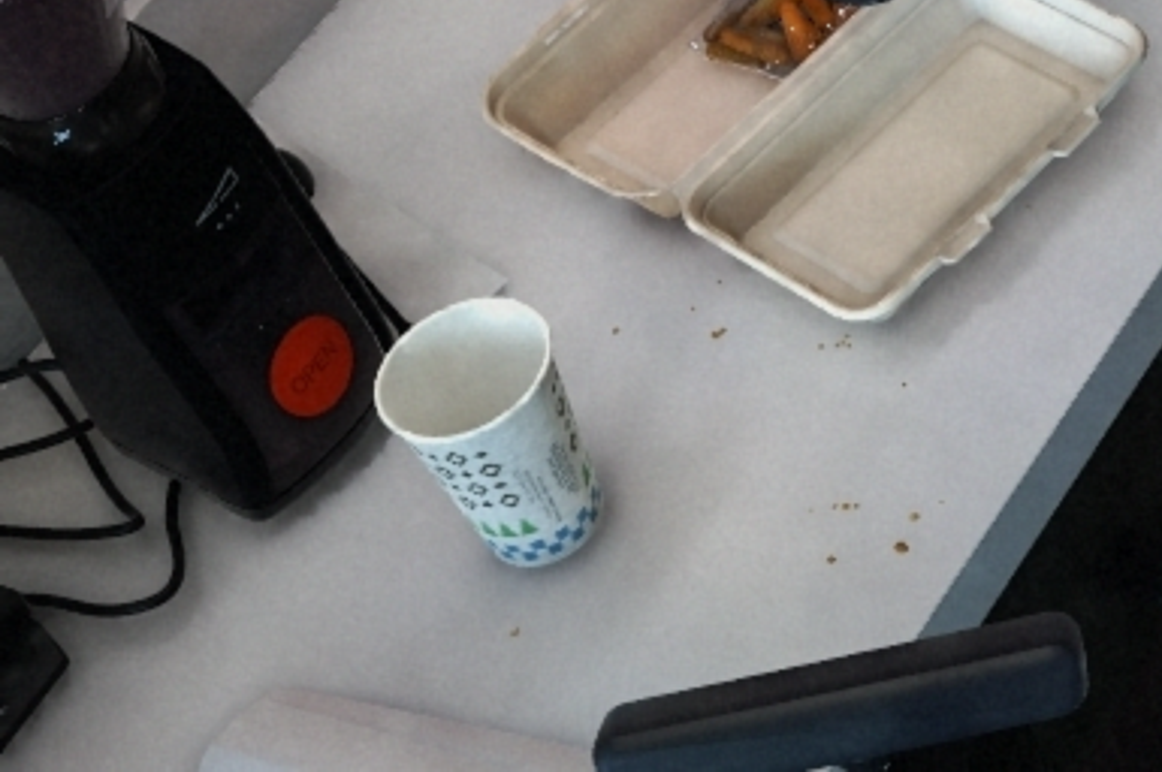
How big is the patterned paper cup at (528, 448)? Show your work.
True size ≈ 13.2 cm
Edges: (422, 321), (595, 527)
Size in the image = √((595 - 422)² + (527 - 321)²) = 269 px
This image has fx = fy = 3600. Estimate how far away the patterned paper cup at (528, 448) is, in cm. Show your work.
Distance = focal length · true size / size in the image = 3600 · 13.2 / 269 = 176.7 cm
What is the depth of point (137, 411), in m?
1.813
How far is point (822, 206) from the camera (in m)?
1.857
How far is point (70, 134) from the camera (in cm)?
169.9
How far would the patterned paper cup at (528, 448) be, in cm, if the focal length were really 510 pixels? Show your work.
Distance = focal length · true size / size in the image = 510 · 13.2 / 269 = 25.0 cm
